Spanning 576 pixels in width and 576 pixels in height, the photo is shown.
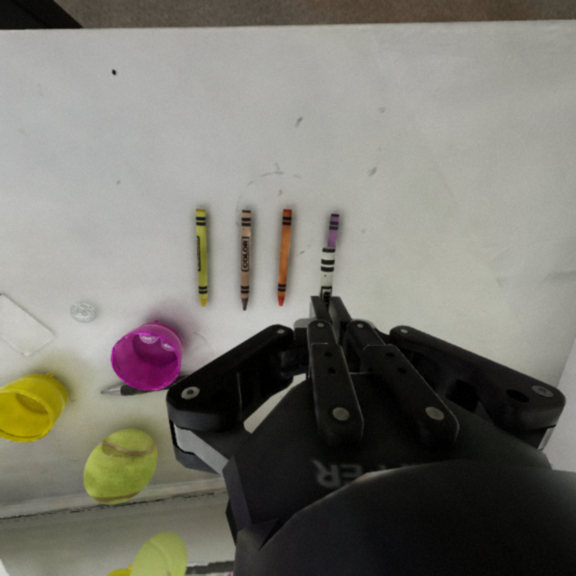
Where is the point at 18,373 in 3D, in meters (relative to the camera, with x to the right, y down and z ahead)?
(-0.265, 0.084, 0.268)

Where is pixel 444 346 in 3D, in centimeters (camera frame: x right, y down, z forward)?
(6.4, 2.4, 11.3)

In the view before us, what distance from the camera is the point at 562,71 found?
0.217m

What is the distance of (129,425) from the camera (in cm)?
30.0

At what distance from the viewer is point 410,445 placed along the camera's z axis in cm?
7.1

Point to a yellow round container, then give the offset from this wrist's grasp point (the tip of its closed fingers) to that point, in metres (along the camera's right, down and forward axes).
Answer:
(30, 399), offset (-0.280, 0.097, 0.100)

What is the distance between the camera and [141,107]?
0.203 meters

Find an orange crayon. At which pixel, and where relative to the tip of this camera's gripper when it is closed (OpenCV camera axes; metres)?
(286, 224), offset (-0.024, -0.069, 0.059)

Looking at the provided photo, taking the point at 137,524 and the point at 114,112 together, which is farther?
the point at 137,524

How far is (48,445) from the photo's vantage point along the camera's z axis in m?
0.300

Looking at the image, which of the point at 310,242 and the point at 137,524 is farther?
the point at 137,524

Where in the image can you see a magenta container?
(139, 364)

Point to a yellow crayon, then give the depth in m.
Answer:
[204, 292], 0.248 m

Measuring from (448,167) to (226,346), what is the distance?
0.261m

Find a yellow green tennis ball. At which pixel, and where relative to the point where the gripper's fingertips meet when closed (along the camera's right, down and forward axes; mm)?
(129, 450), offset (-174, 141, 87)

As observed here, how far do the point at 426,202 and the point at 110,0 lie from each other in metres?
1.185

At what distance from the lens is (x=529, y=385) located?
3.59 inches

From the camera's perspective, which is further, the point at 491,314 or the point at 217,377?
the point at 491,314

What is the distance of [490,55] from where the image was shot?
0.210m

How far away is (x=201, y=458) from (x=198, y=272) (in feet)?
0.591

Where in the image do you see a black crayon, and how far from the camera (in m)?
(326, 283), 0.161 m

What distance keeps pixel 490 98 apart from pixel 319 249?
18.1 centimetres

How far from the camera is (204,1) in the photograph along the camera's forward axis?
84.4cm
